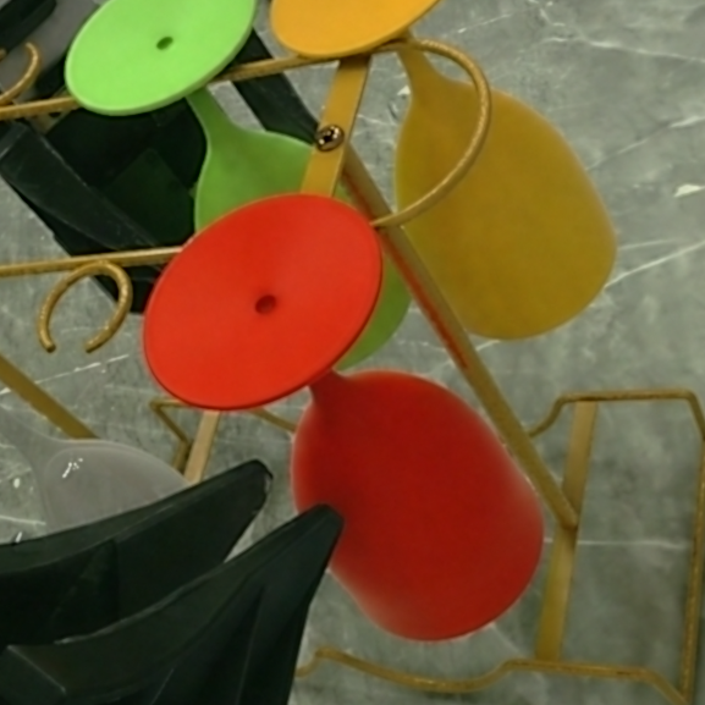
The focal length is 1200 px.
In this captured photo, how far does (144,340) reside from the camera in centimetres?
35.4

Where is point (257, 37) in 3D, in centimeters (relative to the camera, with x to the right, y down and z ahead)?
(-4.2, -13.9, 53.3)

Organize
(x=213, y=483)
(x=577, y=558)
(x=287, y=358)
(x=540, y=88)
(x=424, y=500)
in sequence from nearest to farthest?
(x=287, y=358), (x=213, y=483), (x=424, y=500), (x=577, y=558), (x=540, y=88)

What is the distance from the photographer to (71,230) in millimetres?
535

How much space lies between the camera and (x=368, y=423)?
15.23 inches

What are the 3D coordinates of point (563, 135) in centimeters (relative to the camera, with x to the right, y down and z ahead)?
(14.4, -14.8, 81.4)

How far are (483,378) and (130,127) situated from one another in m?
0.203

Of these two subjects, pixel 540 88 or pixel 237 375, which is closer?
pixel 237 375

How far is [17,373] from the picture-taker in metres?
0.575

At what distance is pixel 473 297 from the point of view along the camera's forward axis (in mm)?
492

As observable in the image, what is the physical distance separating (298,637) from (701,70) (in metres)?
0.574

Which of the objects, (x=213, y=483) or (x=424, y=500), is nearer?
(x=213, y=483)

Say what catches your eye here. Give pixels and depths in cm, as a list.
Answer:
- green wine glass (182, 17): 44.1 cm
- red wine glass (449, 574): 41.4 cm
- gold wine glass rack (348, 93): 39.1 cm

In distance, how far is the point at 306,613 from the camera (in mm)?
362

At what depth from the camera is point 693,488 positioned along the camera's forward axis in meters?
0.630

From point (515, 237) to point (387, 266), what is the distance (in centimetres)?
7.5

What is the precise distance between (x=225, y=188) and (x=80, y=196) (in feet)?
0.238

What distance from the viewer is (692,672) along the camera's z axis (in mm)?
572
